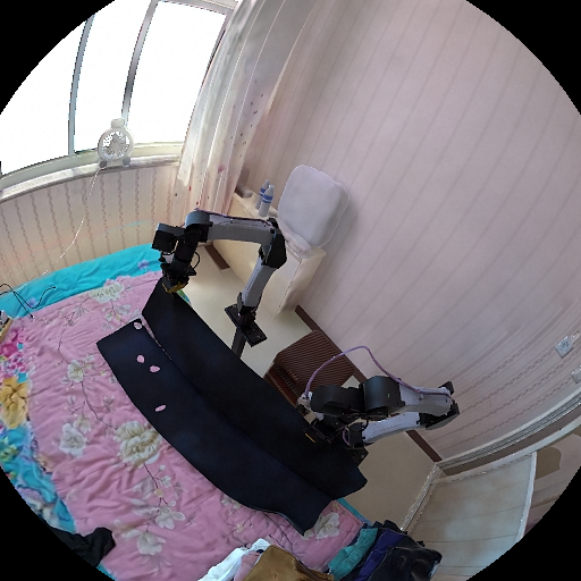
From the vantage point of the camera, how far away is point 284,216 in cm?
141.5

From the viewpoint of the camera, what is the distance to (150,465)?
46.3 centimetres

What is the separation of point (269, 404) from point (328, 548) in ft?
1.82

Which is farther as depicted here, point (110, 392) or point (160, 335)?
point (160, 335)

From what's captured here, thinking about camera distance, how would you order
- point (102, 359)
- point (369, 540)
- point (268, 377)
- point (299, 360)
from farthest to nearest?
point (268, 377) > point (299, 360) > point (102, 359) > point (369, 540)

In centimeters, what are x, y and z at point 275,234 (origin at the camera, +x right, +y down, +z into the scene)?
(-4.2, -15.3, 62.4)

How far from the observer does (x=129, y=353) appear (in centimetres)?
66.8

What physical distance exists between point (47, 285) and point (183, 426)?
2.939 feet

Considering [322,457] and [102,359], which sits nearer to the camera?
[322,457]

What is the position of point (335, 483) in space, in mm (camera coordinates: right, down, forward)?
(138, 596, 538)

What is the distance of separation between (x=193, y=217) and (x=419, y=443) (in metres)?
1.87

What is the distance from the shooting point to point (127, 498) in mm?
350

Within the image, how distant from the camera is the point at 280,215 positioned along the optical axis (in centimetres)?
143.9

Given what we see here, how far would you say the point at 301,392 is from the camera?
0.90 meters

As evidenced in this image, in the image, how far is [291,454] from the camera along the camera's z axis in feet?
1.93

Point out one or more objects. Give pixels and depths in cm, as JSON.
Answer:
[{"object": "teal ribbed sweater", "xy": [363, 539], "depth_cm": 38.7}, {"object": "dark trousers", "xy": [240, 454], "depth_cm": 58.5}, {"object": "small white desk fan", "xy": [111, 162], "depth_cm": 94.0}, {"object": "purple folded garment", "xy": [390, 535], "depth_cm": 35.5}]

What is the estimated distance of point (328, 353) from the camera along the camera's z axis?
1023mm

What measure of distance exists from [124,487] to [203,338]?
1.822 ft
